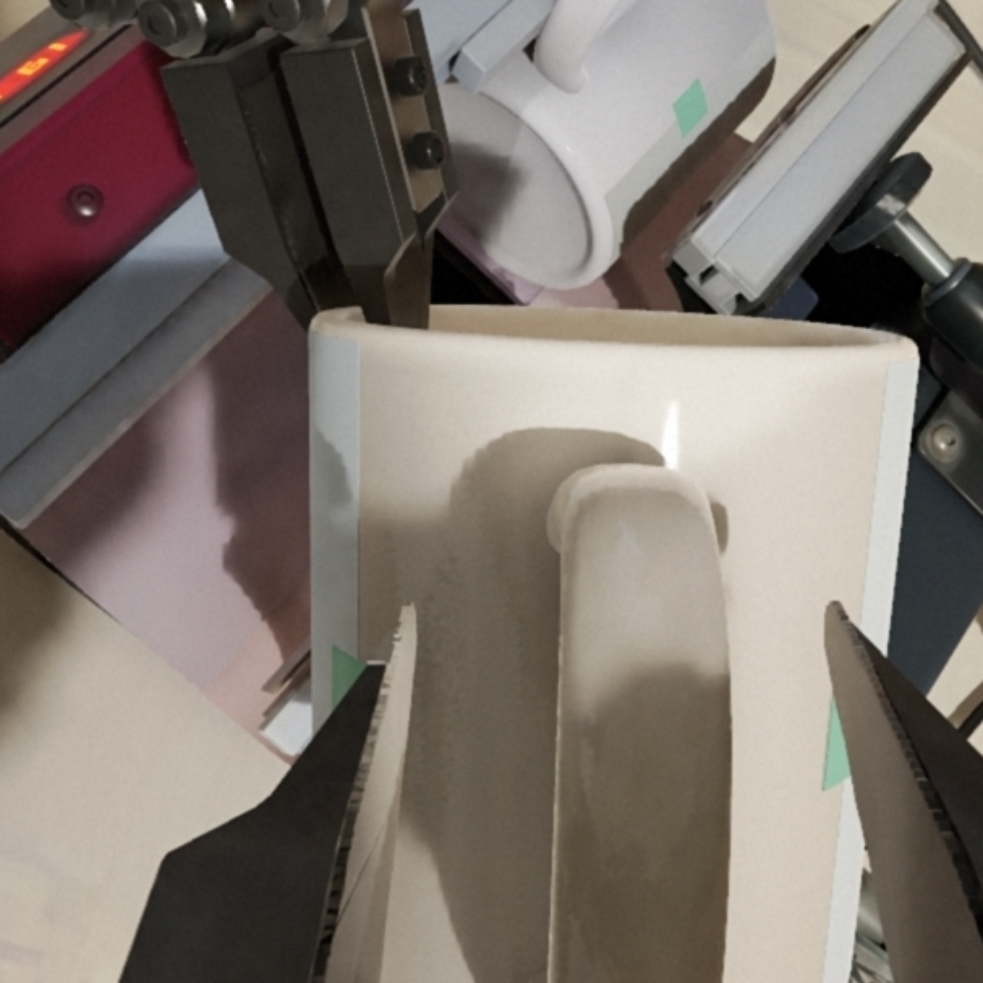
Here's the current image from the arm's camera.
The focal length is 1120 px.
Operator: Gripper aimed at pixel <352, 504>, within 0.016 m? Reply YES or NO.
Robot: NO.
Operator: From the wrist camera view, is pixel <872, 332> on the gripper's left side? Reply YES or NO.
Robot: NO.
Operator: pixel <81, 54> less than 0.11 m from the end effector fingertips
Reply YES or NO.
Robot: NO.
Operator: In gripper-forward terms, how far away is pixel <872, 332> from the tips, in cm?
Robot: ~7.1 cm.
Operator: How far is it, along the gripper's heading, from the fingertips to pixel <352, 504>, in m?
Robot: ~0.033 m.
